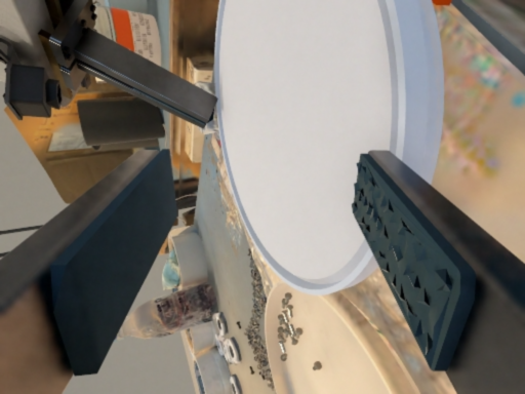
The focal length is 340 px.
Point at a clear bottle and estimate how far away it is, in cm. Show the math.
Location: (188, 315)
Edge pixels: (123, 328), (216, 298)
Apparent size = √((216 - 123)² + (328 - 298)²) = 98 px
Real size ≈ 14.0 cm
Depth = focal length · real size / apparent size = 340 · 14.0 / 98 = 48.6 cm
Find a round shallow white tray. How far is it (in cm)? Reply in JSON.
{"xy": [413, 42], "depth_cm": 9.0}
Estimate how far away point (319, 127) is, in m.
0.13
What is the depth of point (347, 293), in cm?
19.2
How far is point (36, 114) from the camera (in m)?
0.21
